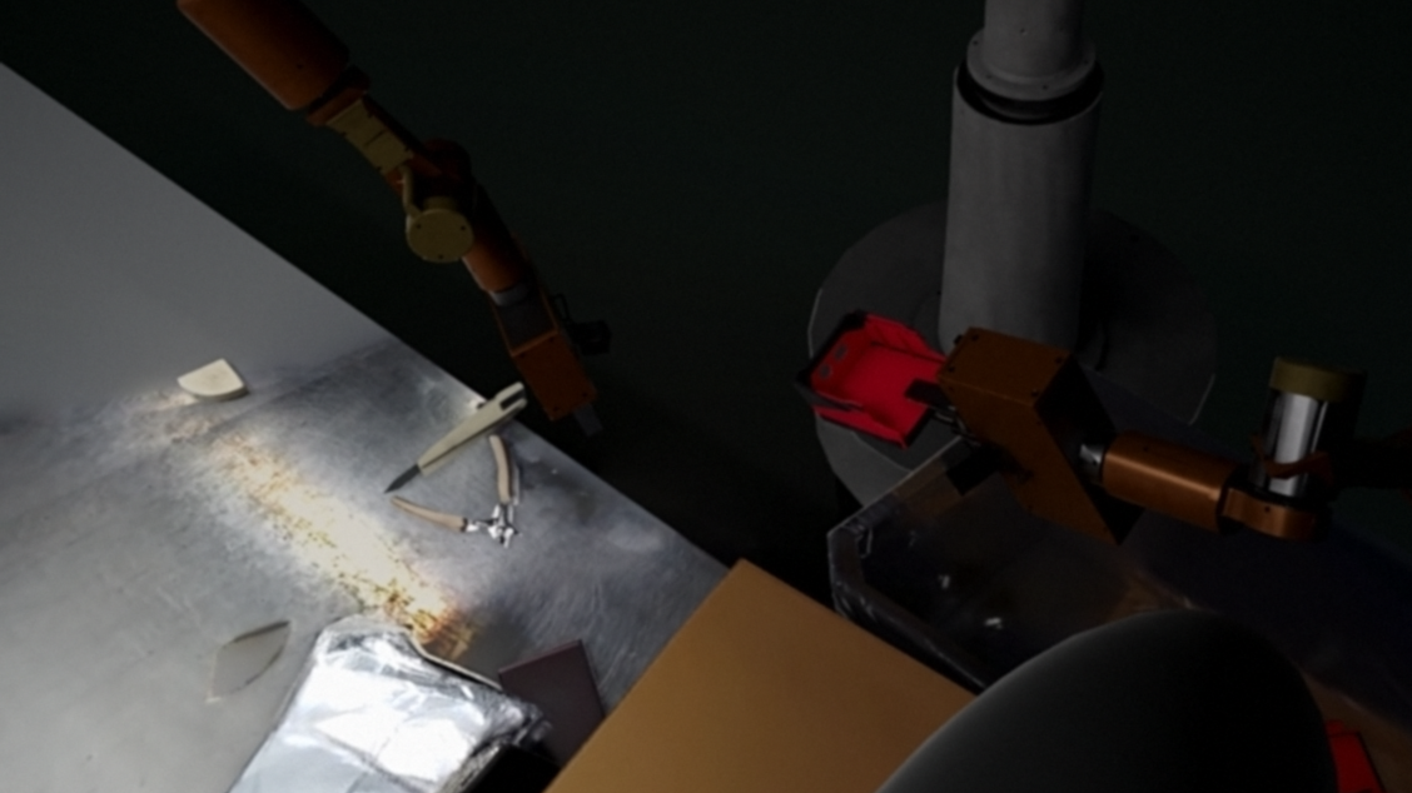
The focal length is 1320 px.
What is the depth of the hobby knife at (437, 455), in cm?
124.2
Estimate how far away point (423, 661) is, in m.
1.110
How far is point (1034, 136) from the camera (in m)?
1.397
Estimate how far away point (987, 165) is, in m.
1.448
